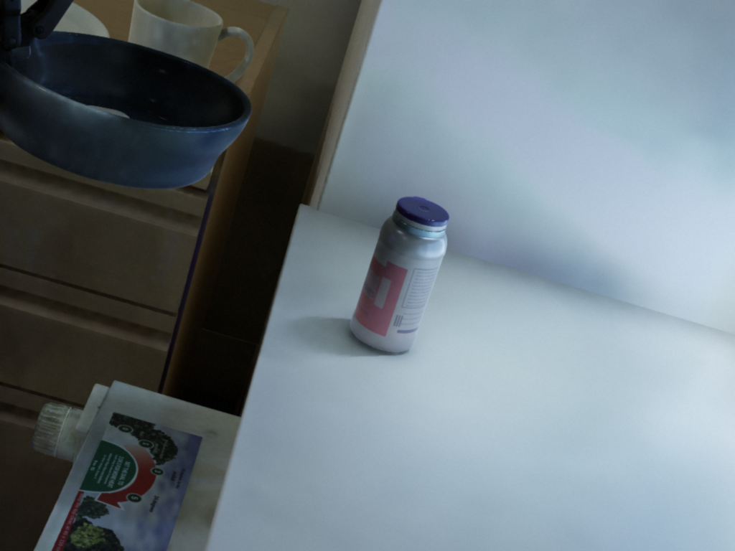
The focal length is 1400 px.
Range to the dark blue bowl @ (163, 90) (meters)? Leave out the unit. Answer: 1.1
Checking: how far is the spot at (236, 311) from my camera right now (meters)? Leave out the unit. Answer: 2.3
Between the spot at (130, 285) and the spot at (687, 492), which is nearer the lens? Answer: spot at (687, 492)
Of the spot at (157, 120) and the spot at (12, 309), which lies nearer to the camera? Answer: spot at (157, 120)
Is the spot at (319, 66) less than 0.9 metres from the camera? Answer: No
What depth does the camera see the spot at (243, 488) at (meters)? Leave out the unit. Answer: 0.8
